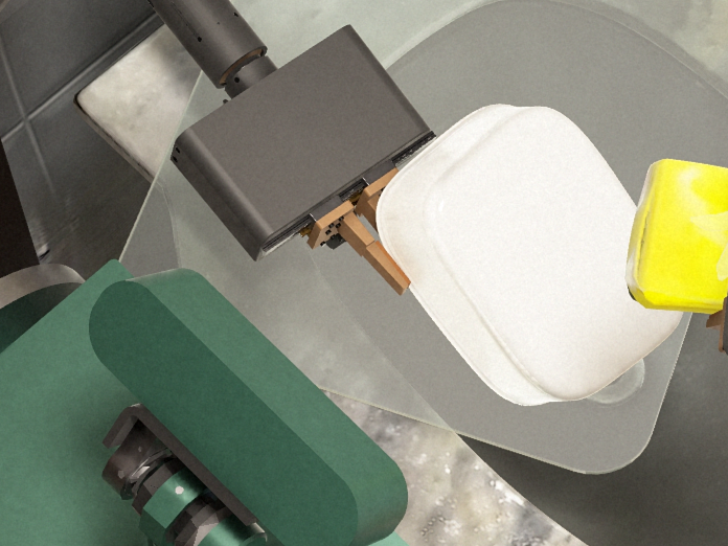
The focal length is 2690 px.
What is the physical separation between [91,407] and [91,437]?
16 millimetres

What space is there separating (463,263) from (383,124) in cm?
13.0

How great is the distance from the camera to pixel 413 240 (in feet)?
5.45

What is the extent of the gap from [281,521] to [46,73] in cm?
104.7

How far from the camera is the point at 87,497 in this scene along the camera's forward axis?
4.227 ft

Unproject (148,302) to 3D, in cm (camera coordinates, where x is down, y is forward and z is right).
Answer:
(1.3, 113.5, -9.1)

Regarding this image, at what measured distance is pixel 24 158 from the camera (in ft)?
7.10

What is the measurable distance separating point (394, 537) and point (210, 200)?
0.48 meters

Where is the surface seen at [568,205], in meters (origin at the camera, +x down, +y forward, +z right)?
(-0.041, 1.652, 0.126)

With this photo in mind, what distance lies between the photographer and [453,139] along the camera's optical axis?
1.69m

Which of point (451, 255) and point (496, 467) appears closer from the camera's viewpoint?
point (451, 255)

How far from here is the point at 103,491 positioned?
50.77 inches

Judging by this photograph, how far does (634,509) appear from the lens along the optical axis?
186.7cm

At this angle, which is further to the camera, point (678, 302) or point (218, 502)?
point (678, 302)

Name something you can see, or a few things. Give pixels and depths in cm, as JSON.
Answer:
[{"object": "white plastic tub", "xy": [508, 260], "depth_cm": 164.0}]

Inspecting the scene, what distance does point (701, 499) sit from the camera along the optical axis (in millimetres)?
1868

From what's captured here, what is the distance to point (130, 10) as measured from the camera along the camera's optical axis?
84.00 inches
